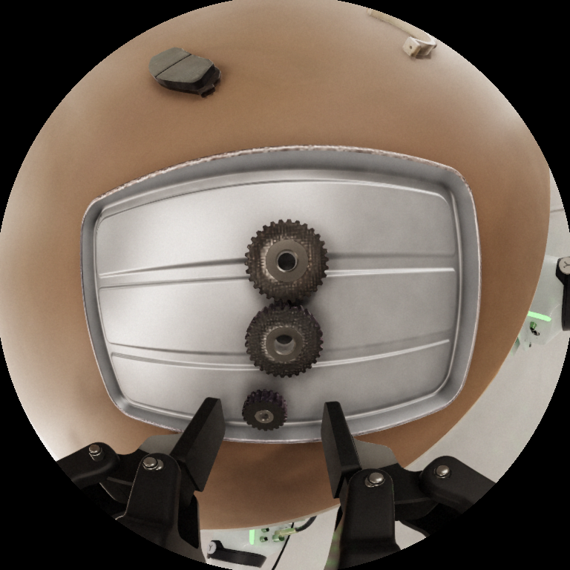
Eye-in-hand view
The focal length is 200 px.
gripper line to point column 83, row 349, vertical (wrist cam) (centimeters; use signs: + is down) = -0.5
the small black gear located at column 263, row 404 separation from fingertips (centimeters) = 0.8
Camera frame vertical offset sign from the tool axis for point column 130, row 246 = up
fingertips → point column 253, row 410 (centimeters) = 1.1
lateral gap from the jaws to point column 83, row 349 (centimeters; use signs: + is right) = -15.4
